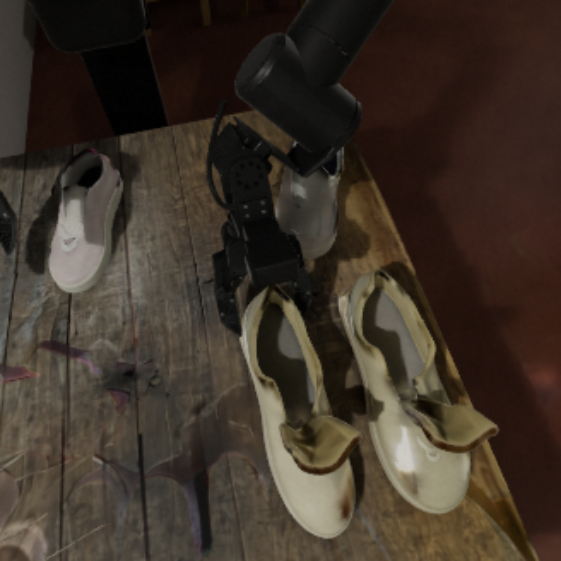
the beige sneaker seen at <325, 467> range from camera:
0.433m
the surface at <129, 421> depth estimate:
0.598m
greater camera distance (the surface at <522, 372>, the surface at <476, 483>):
The surface at <522, 372>
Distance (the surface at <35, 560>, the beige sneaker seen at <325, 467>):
0.378m
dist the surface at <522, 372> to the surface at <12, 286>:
1.521m
